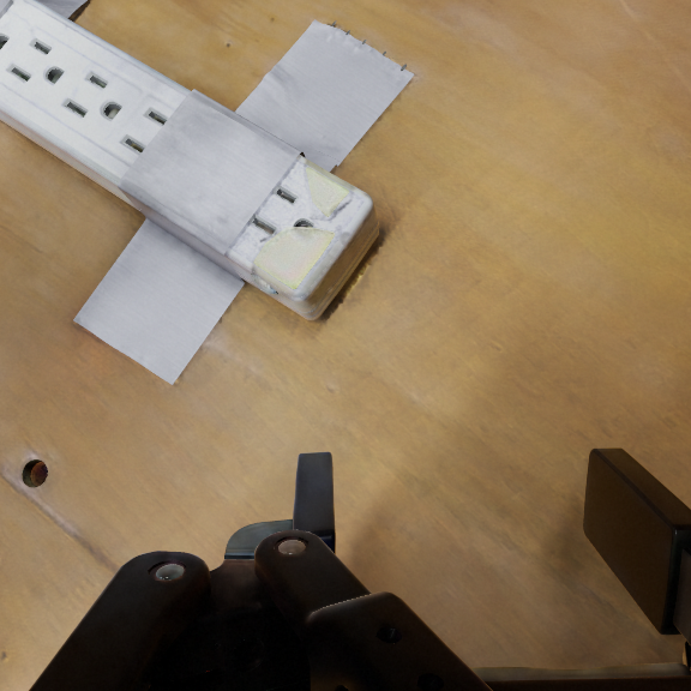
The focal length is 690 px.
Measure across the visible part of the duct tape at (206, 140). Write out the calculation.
Actual size ~ 15.1 cm
Opposite edges: (101, 339), (343, 30)
Apparent size = sqrt((343 - 101)**2 + (339 - 30)**2) = 392 px
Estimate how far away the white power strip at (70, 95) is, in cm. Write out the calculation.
Actual size ~ 4.5 cm
Opposite edges: (41, 146), (104, 40)
Apparent size = sqrt((104 - 41)**2 + (146 - 40)**2) = 123 px
Distance = focal length * actual size / apparent size = 690 * 4.5 / 123 = 25.2 cm
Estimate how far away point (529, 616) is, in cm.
21.6
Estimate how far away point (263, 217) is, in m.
0.228
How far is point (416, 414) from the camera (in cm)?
23.5
